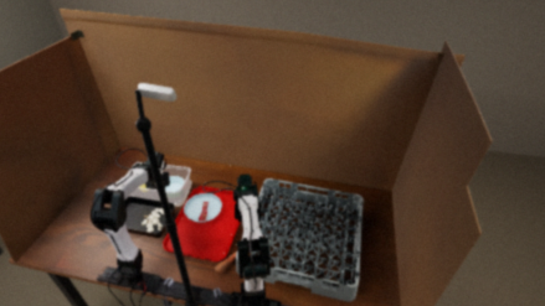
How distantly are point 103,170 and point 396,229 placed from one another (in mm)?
1592

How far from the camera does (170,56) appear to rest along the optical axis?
1580mm

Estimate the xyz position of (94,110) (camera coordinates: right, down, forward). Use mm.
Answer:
(-959, -228, 1800)

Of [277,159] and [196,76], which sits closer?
[196,76]

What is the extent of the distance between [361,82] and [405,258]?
0.751 m

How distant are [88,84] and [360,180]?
151.6 cm

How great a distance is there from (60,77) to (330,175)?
141.7 centimetres

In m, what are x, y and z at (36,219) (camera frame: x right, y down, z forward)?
(-1.071, 0.304, 1.517)

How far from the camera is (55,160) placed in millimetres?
1579

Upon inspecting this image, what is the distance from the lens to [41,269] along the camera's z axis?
142.9 centimetres

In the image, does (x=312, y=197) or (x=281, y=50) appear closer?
(x=281, y=50)

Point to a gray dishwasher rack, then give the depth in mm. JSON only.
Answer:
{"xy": [276, 275], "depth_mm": 1350}

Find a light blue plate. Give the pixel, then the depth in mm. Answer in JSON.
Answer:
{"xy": [215, 202], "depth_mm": 1707}

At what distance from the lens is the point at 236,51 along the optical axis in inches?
58.56

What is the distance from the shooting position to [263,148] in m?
1.807

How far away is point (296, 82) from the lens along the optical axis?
1517 mm

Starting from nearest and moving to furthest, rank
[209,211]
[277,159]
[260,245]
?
[260,245] < [209,211] < [277,159]

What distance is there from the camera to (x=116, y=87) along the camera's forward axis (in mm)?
1774

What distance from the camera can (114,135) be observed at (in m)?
1.987
